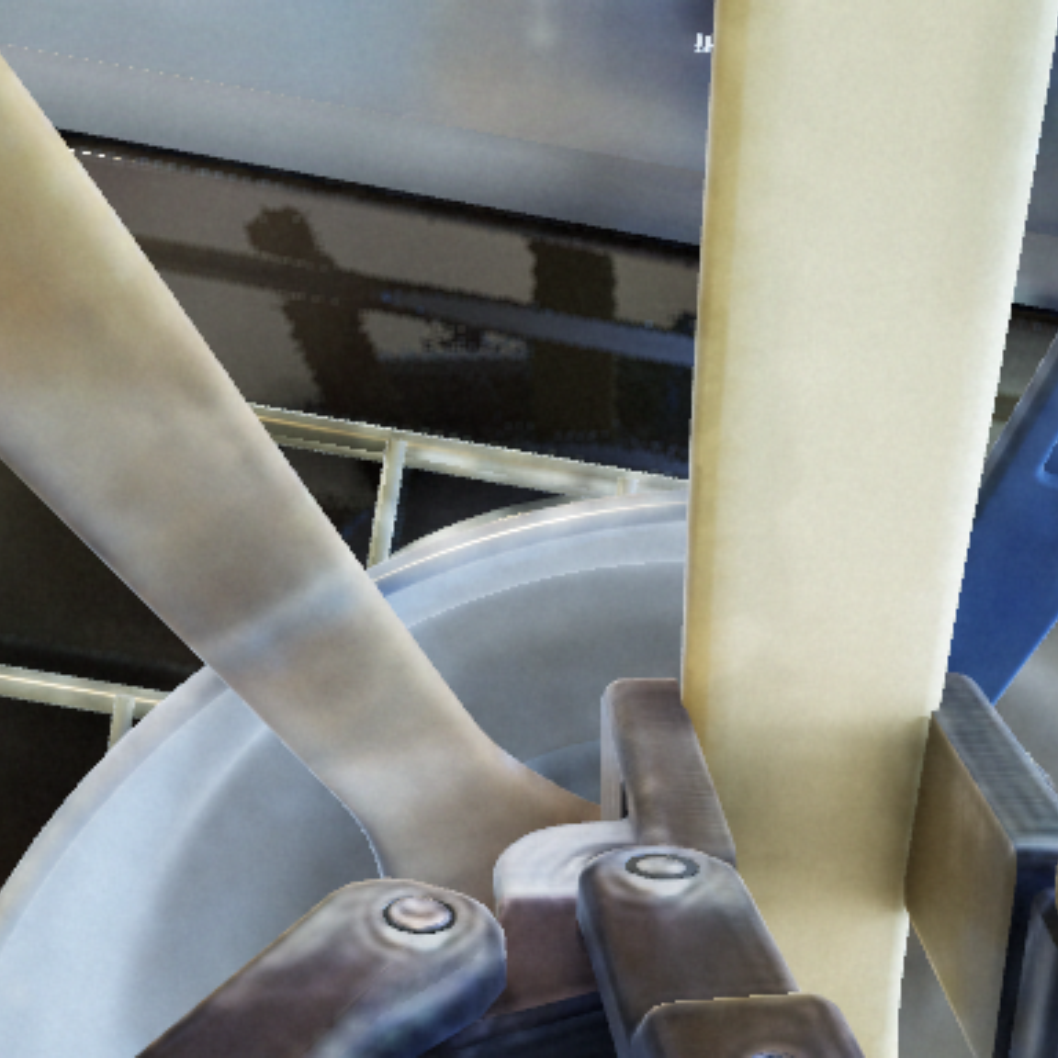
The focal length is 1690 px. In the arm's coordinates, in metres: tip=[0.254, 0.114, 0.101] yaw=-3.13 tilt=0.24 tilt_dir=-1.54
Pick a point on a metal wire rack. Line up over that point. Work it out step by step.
Metal wire rack: at (59, 687)
Where the gripper would land: (654, 613)
Gap right in the picture ≈ -0.108 m
Gap up in the picture ≈ -0.016 m
Picture right, in the arm's axes = (cos(yaw), sin(yaw)) = (cos(-3.13), sin(-3.13)) = (-1.000, -0.012)
Picture up, in the arm's axes = (-sin(yaw), cos(yaw)) = (0.012, -1.000)
Move = gap right · picture right + gap up · picture up = -0.108 · (-1.000, -0.012) + (-0.016) · (0.012, -1.000) = (0.108, 0.017) m
Goal = tip + move = (0.254, 0.114) + (0.108, 0.017) = (0.362, 0.131) m
Distance to move = √(0.108² + 0.017²) = 0.109 m
Lined up to begin with (within 0.02 m)? 0.109 ≥ 0.02, so no
